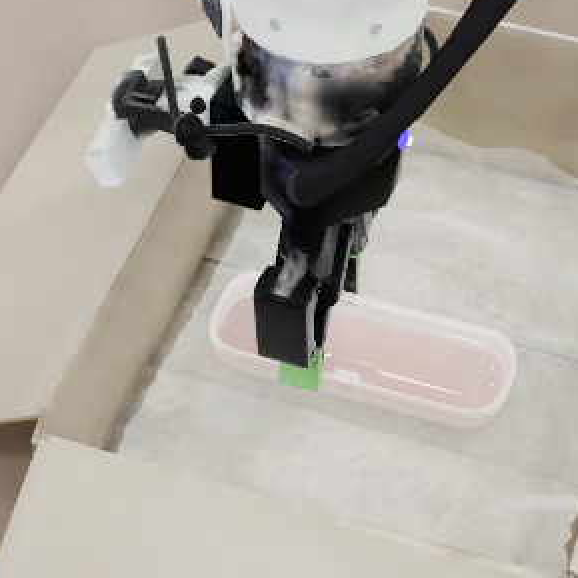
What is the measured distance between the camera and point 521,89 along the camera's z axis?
1078mm

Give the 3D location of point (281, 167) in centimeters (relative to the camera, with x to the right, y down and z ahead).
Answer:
(-0.4, -5.7, 87.1)

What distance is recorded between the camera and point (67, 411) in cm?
89.6

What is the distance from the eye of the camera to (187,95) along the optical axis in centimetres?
89.8

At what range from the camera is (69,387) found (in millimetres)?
890

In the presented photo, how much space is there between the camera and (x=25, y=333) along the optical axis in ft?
3.038

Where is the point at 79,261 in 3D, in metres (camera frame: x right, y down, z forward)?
(-0.109, -0.014, 0.957)

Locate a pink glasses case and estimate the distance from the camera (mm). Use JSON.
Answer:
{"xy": [483, 361], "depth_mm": 961}

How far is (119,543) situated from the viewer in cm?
82.8

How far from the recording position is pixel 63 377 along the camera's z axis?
0.880 m

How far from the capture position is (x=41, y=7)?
1.235 m
